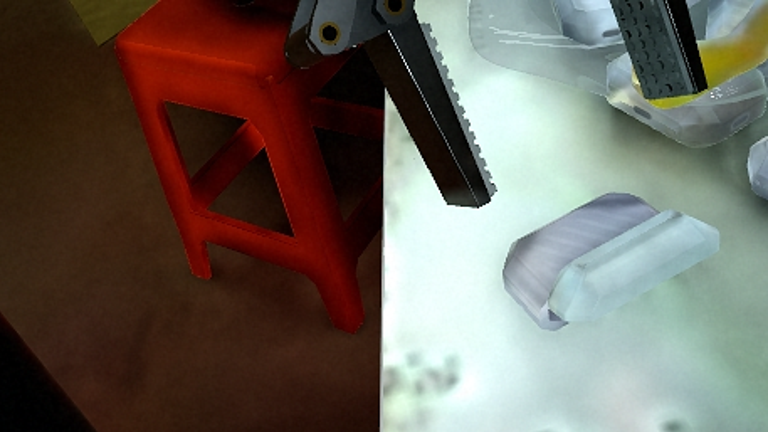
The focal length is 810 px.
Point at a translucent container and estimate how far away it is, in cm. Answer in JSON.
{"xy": [622, 94], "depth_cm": 32.6}
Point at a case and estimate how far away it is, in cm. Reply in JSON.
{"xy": [578, 274], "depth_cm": 24.3}
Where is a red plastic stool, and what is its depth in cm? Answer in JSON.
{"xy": [212, 37], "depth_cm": 103.9}
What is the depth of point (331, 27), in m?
0.214
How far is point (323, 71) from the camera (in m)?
1.048
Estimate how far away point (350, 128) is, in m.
1.413
